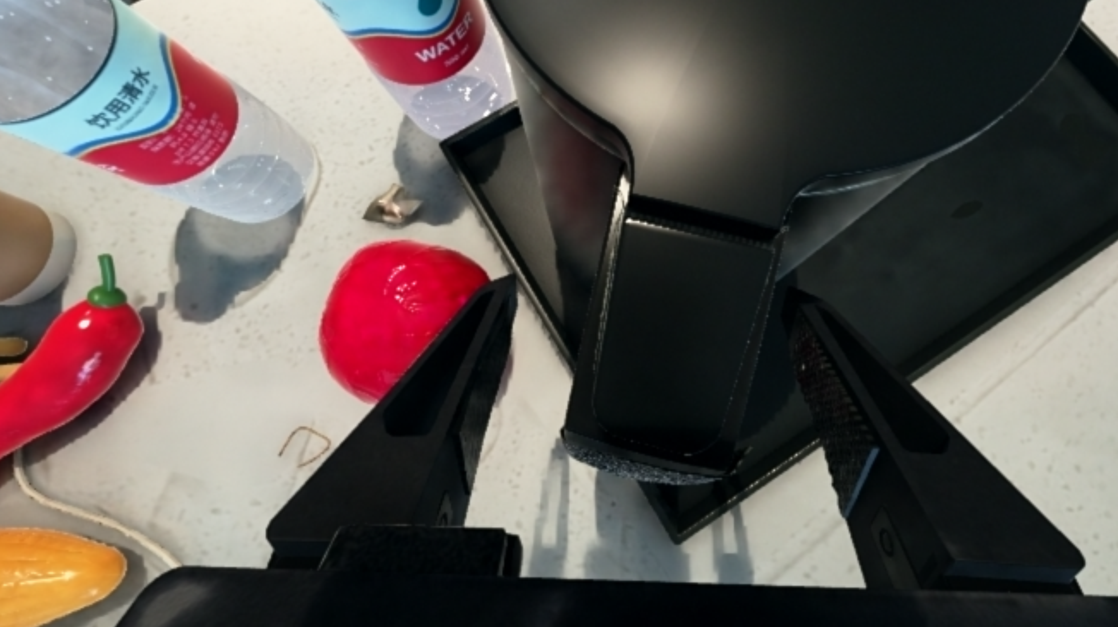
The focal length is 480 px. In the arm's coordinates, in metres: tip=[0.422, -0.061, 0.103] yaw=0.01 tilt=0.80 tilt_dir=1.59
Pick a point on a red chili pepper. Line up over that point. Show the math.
Red chili pepper: at (62, 391)
Going straight down, the gripper lands at: (634, 325)
Gap right in the image ≈ -0.270 m
Gap up in the image ≈ -0.035 m
Image right, in the arm's axes = (cos(yaw), sin(yaw)) = (cos(0.01), sin(0.01)) = (1.000, 0.010)
Image up, in the arm's axes = (-sin(yaw), cos(yaw)) = (-0.010, 1.000)
Move = gap right × image right + gap up × image up = -0.270 × (1.000, 0.010) + (-0.035) × (-0.010, 1.000) = (-0.270, -0.038) m
Goal = tip + move = (0.422, -0.061) + (-0.270, -0.038) = (0.152, -0.099) m
Distance to move = √((-0.270)² + (-0.038)²) = 0.273 m
Lined up before moving (within 0.02 m)? 0.273 ≥ 0.02, so no
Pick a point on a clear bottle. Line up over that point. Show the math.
Clear bottle: at (31, 77)
Going straight down, the gripper lands at: (634, 325)
Gap right in the image ≈ -0.193 m
Gap up in the image ≈ 0.067 m
Image right, in the arm's axes = (cos(yaw), sin(yaw)) = (cos(0.01), sin(0.01)) = (1.000, 0.010)
Image up, in the arm's axes = (-sin(yaw), cos(yaw)) = (-0.010, 1.000)
Move = gap right × image right + gap up × image up = -0.193 × (1.000, 0.010) + 0.067 × (-0.010, 1.000) = (-0.194, 0.065) m
Goal = tip + move = (0.422, -0.061) + (-0.194, 0.065) = (0.228, 0.004) m
Distance to move = √((-0.194)² + 0.065²) = 0.205 m
Lined up before moving (within 0.02 m)? 0.205 ≥ 0.02, so no
